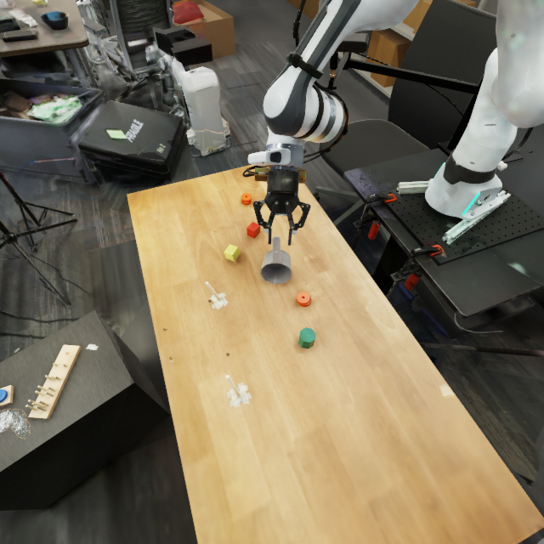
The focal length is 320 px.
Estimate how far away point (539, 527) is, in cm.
58.3
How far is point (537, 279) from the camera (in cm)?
83.7
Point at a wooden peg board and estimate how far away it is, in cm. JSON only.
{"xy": [59, 371], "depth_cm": 96.9}
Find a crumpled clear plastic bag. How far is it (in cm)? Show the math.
Location: (12, 416)
Endpoints: (15, 409), (15, 433)
Apparent size = 433 - 409 = 24 px
Physical size ~ 6.5 cm
Depth = focal length * physical size / apparent size = 320 * 6.5 / 24 = 86.7 cm
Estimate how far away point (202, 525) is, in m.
0.578
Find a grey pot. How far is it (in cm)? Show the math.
Location: (278, 274)
Endpoints: (263, 260), (290, 260)
Apparent size = 290 - 263 = 27 px
Physical size ~ 7.2 cm
Depth = focal length * physical size / apparent size = 320 * 7.2 / 27 = 85.3 cm
